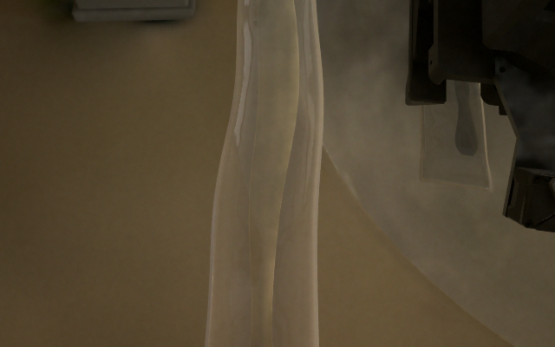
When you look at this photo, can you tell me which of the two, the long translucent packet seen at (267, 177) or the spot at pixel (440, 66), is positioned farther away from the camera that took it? The spot at pixel (440, 66)
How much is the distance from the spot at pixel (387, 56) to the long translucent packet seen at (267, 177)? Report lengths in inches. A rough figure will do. 11 in
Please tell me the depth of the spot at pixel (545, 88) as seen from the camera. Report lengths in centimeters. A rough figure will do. 25 cm
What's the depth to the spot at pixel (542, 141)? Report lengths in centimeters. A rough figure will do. 25 cm
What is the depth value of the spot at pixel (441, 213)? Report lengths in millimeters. 330 mm
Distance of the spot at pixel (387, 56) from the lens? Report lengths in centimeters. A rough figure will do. 40 cm
